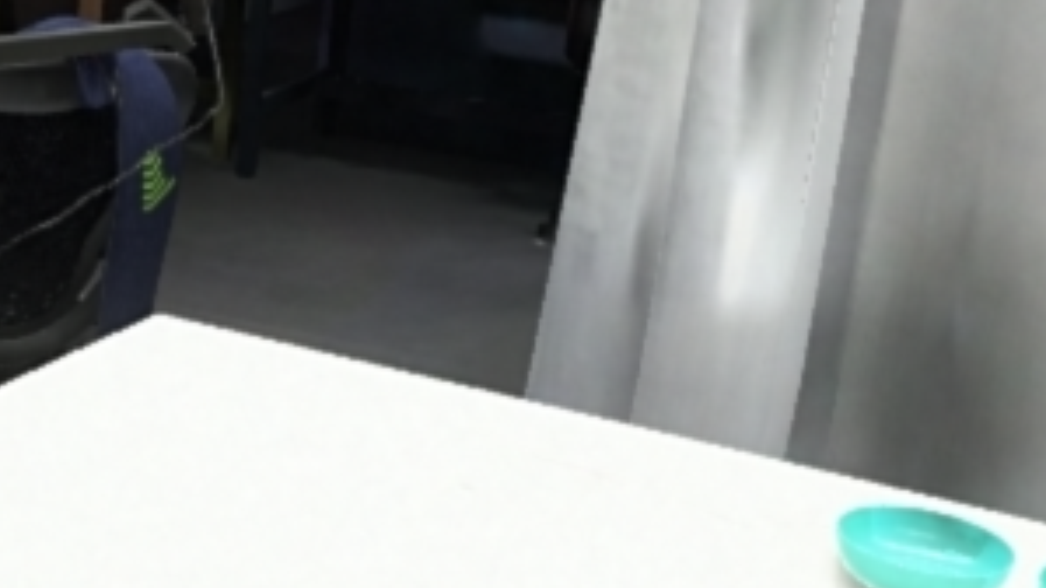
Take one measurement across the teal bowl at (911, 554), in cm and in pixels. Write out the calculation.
Physical size ≈ 14.1 cm
Edge pixels: (836, 534), (1007, 577)
Size in pixels = √((1007 − 836)² + (577 − 534)²) = 176 px
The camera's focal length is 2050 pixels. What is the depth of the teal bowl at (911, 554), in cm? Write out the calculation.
Distance from the camera = focal length × physical size ÷ size in pixels = 2050 × 14.1 ÷ 176 = 164.2 cm
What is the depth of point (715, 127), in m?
2.146
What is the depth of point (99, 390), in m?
1.997
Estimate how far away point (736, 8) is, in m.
2.113
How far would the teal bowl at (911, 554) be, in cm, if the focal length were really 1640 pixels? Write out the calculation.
Distance from the camera = focal length × physical size ÷ size in pixels = 1640 × 14.1 ÷ 176 = 131.4 cm
